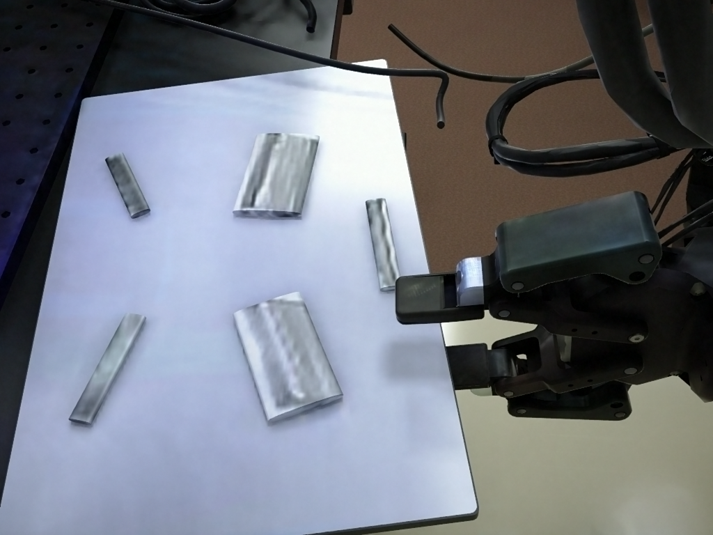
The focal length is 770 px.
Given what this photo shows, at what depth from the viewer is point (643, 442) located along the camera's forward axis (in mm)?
1124

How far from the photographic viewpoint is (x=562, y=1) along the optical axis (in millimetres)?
1838

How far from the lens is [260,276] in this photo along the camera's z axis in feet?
1.268

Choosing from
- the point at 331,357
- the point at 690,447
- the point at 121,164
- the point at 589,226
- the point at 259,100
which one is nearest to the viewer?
the point at 589,226

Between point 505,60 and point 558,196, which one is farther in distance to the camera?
point 505,60

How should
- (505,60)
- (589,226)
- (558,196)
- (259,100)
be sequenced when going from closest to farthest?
(589,226), (259,100), (558,196), (505,60)

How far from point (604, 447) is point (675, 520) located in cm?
13.3

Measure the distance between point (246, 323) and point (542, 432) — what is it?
87.7cm

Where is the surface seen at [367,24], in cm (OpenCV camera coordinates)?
(2.6, -57.9, 183.8)

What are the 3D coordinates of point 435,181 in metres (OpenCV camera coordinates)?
(0.153, -0.166, 1.490)

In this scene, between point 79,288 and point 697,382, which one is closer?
point 697,382

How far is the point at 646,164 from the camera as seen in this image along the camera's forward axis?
1477 mm

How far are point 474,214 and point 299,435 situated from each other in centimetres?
113.9

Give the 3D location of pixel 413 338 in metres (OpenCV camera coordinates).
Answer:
(0.027, 0.033, 0.356)

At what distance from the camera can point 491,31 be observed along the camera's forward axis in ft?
5.852

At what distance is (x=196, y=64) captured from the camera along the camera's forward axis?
51.5cm

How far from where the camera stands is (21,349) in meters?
0.379

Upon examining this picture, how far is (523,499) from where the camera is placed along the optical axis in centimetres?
108.4

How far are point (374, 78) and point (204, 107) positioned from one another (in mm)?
107

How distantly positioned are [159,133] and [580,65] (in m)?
0.245

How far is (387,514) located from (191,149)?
0.813 feet

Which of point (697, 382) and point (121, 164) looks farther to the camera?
point (121, 164)

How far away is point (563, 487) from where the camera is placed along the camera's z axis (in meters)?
1.091
